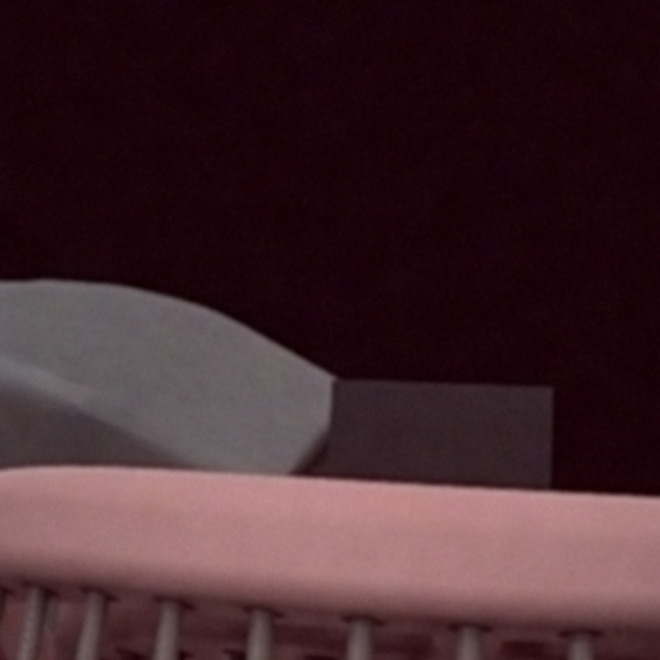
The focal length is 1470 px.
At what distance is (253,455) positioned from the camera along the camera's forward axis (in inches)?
15.72

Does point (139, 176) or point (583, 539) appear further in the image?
point (139, 176)

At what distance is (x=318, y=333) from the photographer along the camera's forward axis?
4.411 feet

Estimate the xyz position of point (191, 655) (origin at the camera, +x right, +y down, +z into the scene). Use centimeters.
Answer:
(-0.8, 1.8, 8.4)

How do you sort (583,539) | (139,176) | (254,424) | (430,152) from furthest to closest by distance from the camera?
1. (139,176)
2. (430,152)
3. (254,424)
4. (583,539)

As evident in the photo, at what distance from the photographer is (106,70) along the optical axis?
130.4 cm

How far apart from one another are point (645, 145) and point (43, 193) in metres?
0.543

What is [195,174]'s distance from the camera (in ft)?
4.294

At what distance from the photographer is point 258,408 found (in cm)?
42.4

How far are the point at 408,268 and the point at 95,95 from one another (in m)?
0.319

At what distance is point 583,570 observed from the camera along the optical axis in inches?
2.61

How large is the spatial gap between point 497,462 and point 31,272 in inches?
45.48

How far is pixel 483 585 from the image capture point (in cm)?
6.6

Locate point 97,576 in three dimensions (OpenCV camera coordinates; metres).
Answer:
(-0.011, 0.012, 0.073)

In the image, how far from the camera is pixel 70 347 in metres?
0.420

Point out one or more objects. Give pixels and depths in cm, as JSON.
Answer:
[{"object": "pink hairbrush", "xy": [526, 620], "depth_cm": 6.6}]

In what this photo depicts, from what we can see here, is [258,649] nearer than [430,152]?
Yes

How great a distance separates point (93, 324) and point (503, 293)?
2.839 feet
